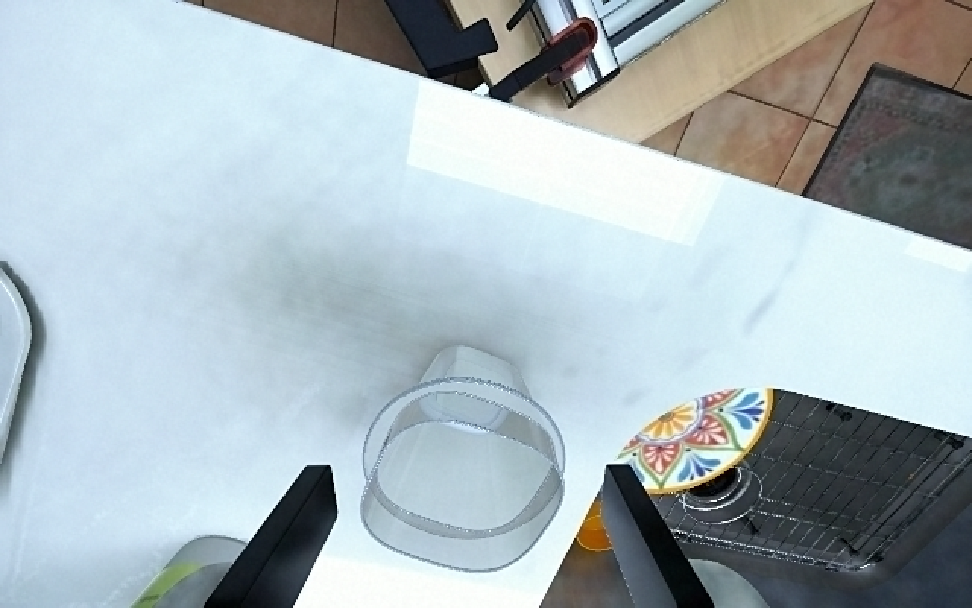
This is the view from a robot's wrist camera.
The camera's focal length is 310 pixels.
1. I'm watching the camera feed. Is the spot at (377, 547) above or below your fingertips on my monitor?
below
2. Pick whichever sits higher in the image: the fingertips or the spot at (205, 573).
the fingertips
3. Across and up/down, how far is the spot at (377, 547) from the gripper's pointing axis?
6.6 centimeters left and 12.5 centimeters down
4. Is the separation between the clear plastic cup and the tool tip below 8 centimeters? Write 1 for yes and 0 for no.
1
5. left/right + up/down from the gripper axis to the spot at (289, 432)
10.4 centimeters left and 3.3 centimeters down
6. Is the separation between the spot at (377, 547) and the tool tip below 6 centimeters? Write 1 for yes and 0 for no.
0
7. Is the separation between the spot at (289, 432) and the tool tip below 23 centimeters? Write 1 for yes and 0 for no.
1
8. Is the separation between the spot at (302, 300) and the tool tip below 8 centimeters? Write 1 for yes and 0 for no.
0
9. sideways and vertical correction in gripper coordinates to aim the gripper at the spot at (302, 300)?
8.2 centimeters left and 4.4 centimeters up
